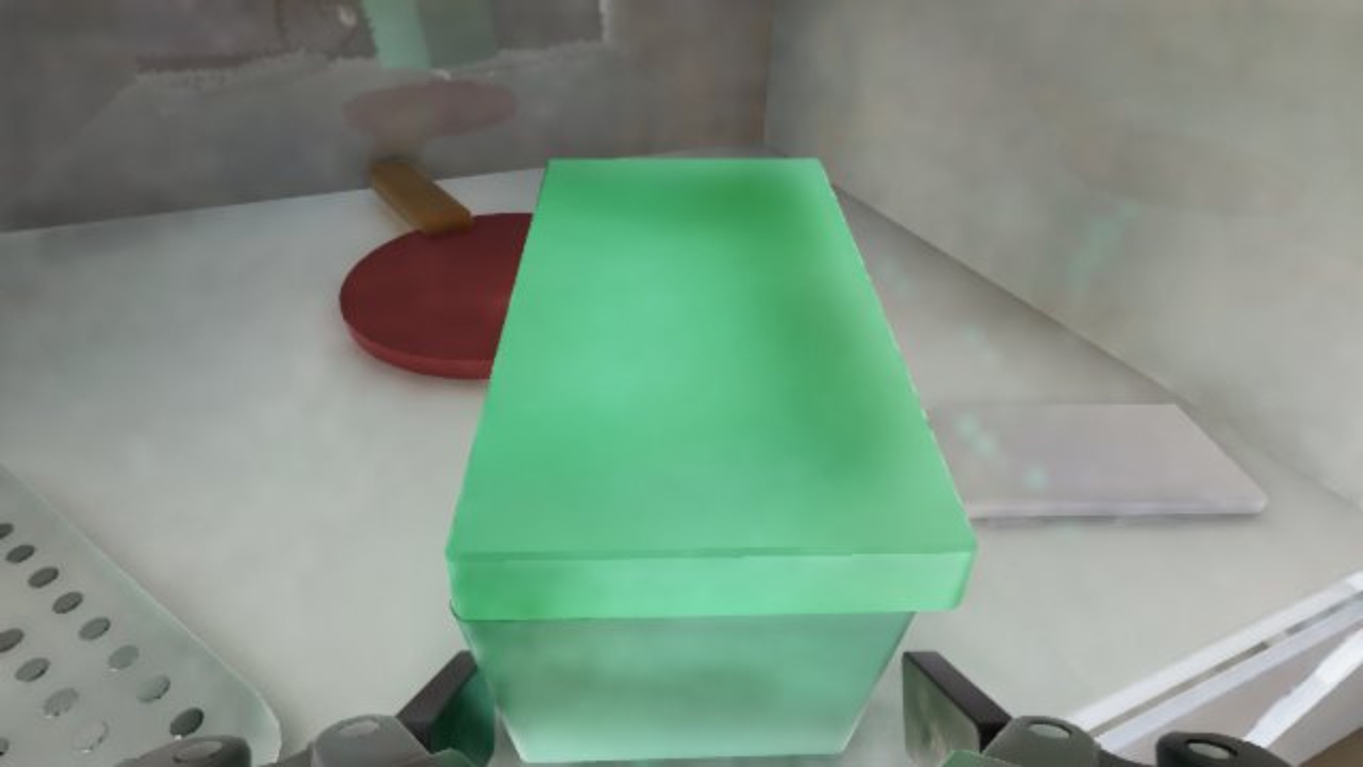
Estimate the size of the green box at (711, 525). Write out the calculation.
Actual span ≈ 15.2 cm
Edges: (708, 160), (713, 756)
Span in pixels = √((713 − 708)² + (756 − 160)²) = 596 px
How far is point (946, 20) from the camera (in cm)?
33.8
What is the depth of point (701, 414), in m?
0.120
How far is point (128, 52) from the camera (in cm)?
36.3
